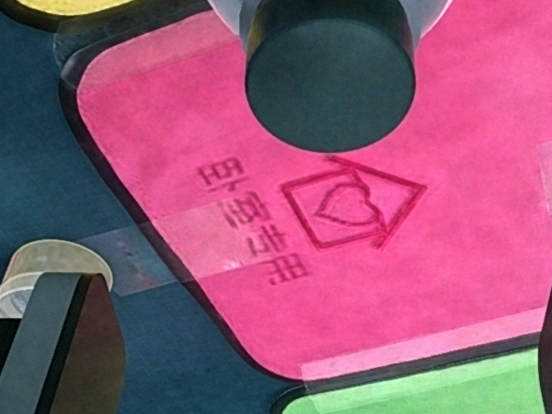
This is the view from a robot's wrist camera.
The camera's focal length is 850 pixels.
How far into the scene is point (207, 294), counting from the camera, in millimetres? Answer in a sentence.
Along the camera's viewing axis, point (207, 294) is 520mm out.

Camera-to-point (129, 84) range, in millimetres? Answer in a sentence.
Point (129, 84) has a depth from the camera of 412mm.

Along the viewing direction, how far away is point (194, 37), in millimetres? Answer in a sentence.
Relative to the camera, point (194, 37) sits at a depth of 390mm.

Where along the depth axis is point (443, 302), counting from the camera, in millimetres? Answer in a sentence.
The distance between the camera and point (443, 302) comes out to 511mm.

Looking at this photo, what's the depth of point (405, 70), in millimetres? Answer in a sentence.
The depth at point (405, 70) is 139mm.

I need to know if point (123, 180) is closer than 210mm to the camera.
no

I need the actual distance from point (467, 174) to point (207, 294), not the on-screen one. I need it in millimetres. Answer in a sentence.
The estimated distance from point (207, 294) to point (467, 174) is 176mm.

